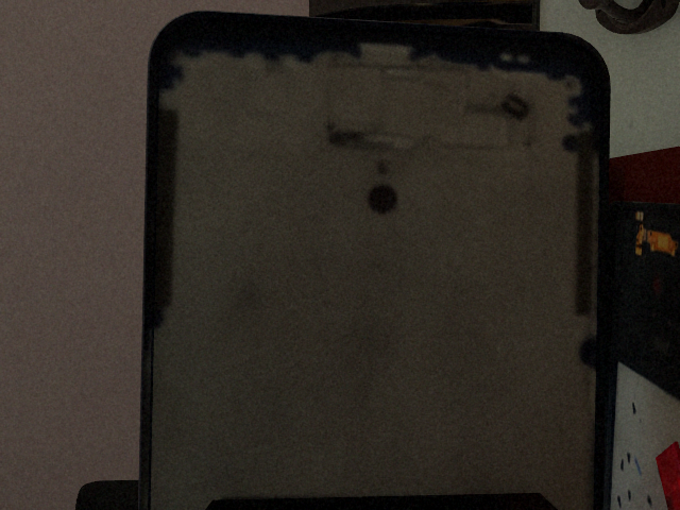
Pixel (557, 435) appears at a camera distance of 13 centimetres.
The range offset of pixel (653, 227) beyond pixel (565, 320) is 13 centimetres.
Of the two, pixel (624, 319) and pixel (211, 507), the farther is pixel (624, 319).
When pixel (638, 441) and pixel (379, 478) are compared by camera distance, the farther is pixel (638, 441).
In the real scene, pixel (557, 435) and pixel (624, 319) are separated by 17 centimetres, point to point.
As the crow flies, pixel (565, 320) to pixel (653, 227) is 15 centimetres.
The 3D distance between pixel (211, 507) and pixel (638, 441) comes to 20 centimetres.
